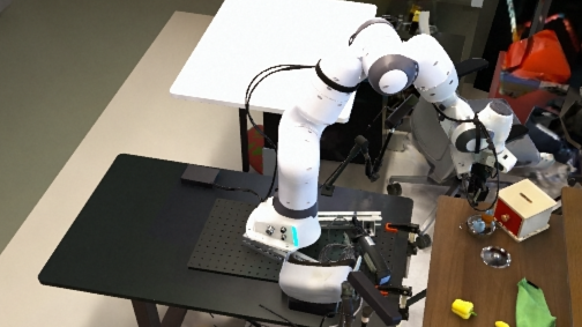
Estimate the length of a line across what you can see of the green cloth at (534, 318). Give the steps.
True size ~ 11.6 cm
Edge pixels: (516, 318), (556, 318)
Size in the image = 556 - 516 = 40 px
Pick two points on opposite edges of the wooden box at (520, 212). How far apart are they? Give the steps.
True size ~ 18.2 cm
Edge pixels: (505, 231), (540, 189)
Size in the image = sqrt((540 - 505)**2 + (231 - 189)**2) = 55 px
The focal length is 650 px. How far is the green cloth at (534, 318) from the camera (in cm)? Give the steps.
Distance = focal length * true size / size in the image = 650 * 11.6 / 40 = 188.5 cm
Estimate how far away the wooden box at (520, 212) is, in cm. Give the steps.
Distance = focal length * true size / size in the image = 650 * 18.2 / 55 = 215.1 cm
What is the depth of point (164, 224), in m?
2.05
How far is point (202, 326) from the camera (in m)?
2.70
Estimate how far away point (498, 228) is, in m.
2.19
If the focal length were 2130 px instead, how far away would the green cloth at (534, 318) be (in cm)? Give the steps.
Distance = focal length * true size / size in the image = 2130 * 11.6 / 40 = 617.7 cm
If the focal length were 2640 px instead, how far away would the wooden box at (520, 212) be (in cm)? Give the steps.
Distance = focal length * true size / size in the image = 2640 * 18.2 / 55 = 873.6 cm
